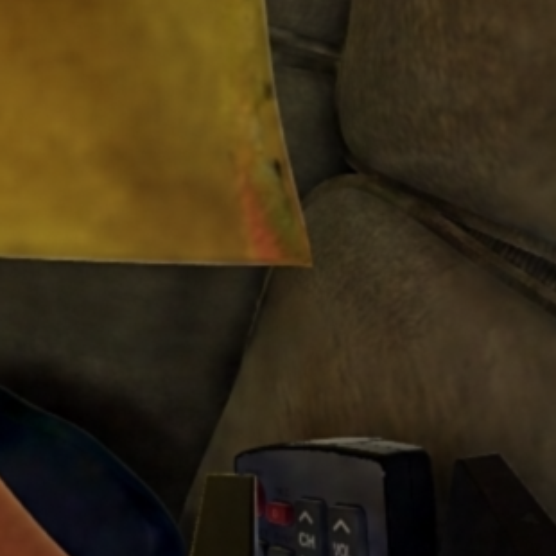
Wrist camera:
1. How far off is the surface at [352, 494] from whoever took this picture, in centimeters?
7.2
2. Which is nearest the camera out of the surface at [461, 63] and the surface at [404, 207]?
surface at [461, 63]
3. how about the surface at [239, 33], is it farther than 6 cm from the camera
Answer yes or no.
yes
4. How far from the camera would you say the surface at [225, 203] is, in centimeters?
10.3
5. Estimate, in the real 3D scene, the distance from the surface at [404, 207] to the surface at [101, 128]. (Unit: centimeters)
8.9
6. Could you work out the distance between the surface at [499, 474] and the surface at [225, 203], in centimeters?
7.1
7. How far away does the surface at [499, 474] sit from the point where this was shot, in centimeters?
7.0
